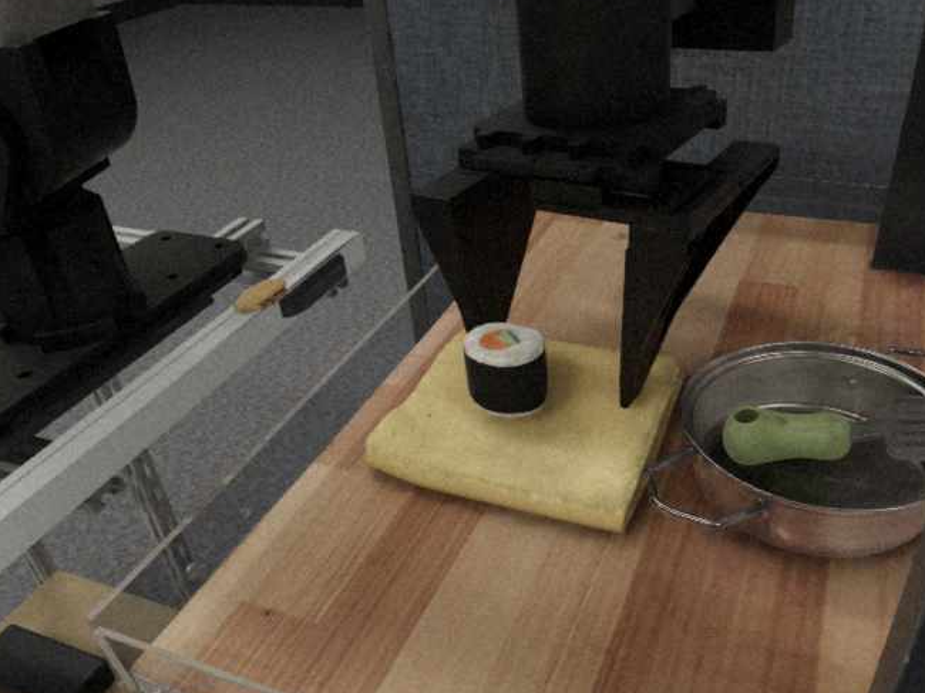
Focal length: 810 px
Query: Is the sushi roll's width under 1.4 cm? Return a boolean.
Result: false
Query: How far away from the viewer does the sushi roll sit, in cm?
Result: 30.9
